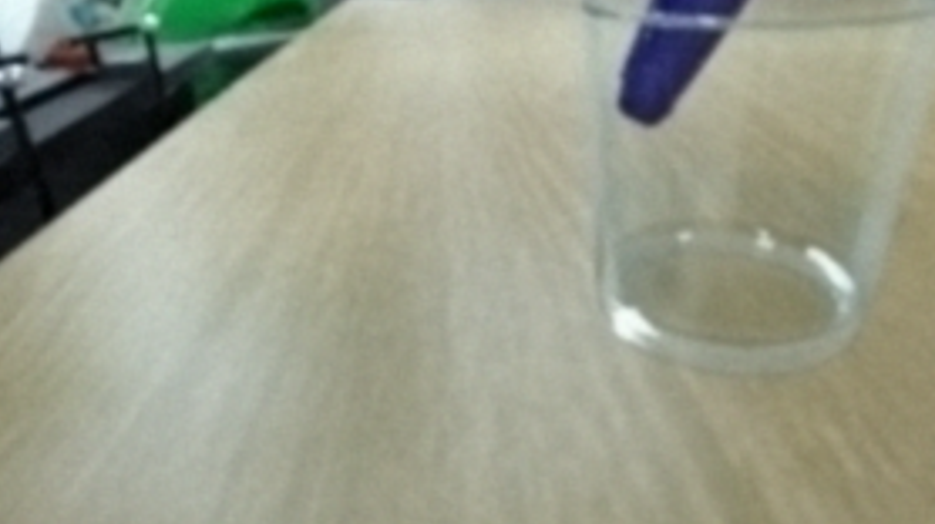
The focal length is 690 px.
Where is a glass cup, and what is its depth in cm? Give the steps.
Location: (778, 199)
Endpoints: (591, 176), (904, 176)
Span in pixels = 904 - 591 = 313 px
Physical span ≈ 6.9 cm
Distance from the camera = focal length · physical span / span in pixels = 690 · 6.9 / 313 = 15.2 cm
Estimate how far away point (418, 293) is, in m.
0.217
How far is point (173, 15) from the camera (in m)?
1.263
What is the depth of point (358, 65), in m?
0.564
